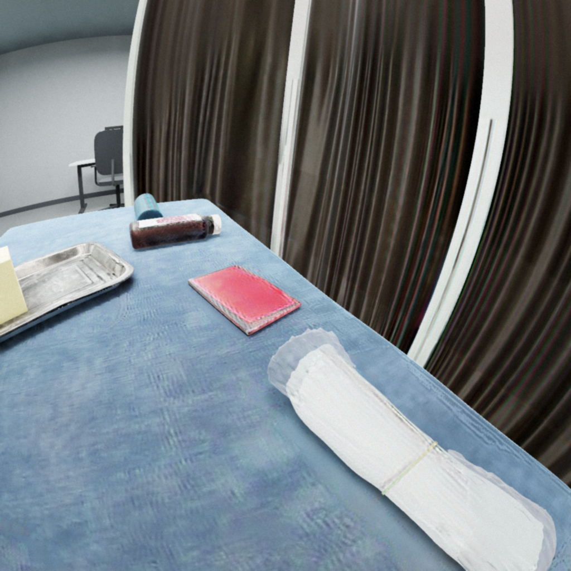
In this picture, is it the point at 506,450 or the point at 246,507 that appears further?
the point at 506,450

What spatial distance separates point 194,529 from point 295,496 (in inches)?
2.44

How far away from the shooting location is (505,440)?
15.9 centimetres

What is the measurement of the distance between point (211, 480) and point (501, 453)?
218 millimetres

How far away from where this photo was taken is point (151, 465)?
0.136 metres

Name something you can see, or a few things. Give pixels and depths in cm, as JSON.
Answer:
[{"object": "silver rectangular tray", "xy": [50, 295], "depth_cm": 26.9}, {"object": "red flat box", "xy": [242, 309], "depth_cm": 28.9}, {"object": "dark brown bottle", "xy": [198, 226], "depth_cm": 44.8}]

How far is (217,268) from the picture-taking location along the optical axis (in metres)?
0.380

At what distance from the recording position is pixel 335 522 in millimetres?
118

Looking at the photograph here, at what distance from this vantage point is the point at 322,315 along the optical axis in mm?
305

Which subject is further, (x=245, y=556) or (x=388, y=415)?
(x=388, y=415)

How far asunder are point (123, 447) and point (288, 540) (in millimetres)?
118

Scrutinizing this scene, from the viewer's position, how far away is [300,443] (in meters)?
0.168

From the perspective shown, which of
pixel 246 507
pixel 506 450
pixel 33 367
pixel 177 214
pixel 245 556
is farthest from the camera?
pixel 177 214

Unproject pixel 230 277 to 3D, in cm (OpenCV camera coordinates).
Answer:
(-6.9, -1.0, 34.7)

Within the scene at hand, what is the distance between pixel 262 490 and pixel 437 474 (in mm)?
100

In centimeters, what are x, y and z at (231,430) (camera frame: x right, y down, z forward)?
(-3.7, 9.8, 17.1)

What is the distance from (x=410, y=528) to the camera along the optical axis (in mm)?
110

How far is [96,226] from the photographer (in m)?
0.507
